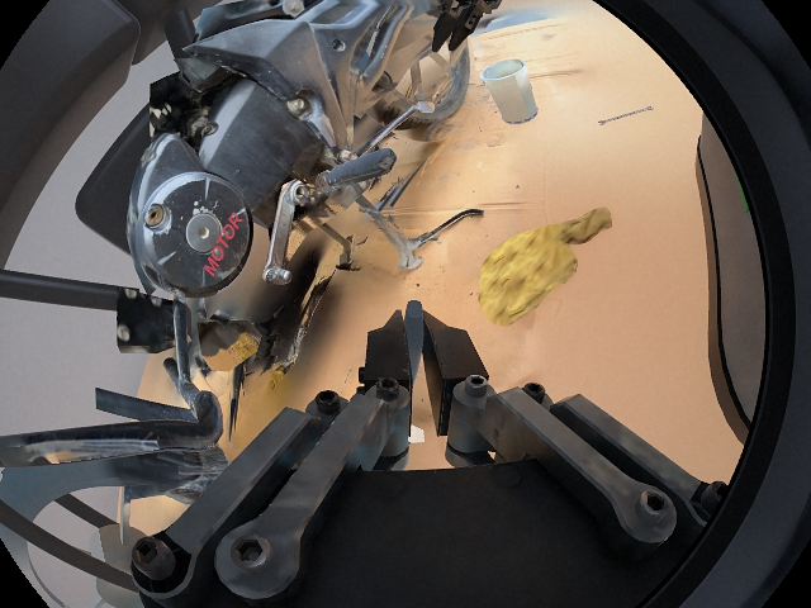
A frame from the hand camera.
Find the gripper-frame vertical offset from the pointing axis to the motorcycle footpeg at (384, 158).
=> 78 millimetres up
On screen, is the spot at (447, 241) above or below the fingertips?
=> Above
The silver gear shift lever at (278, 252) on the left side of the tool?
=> Yes
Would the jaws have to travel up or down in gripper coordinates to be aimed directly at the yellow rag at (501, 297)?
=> Down
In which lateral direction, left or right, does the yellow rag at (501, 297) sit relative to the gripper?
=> Right
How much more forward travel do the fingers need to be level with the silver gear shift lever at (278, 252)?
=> 237 millimetres
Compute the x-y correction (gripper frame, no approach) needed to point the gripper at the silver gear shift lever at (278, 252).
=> 137 millimetres left, 23 millimetres down
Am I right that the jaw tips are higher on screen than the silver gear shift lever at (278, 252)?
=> No
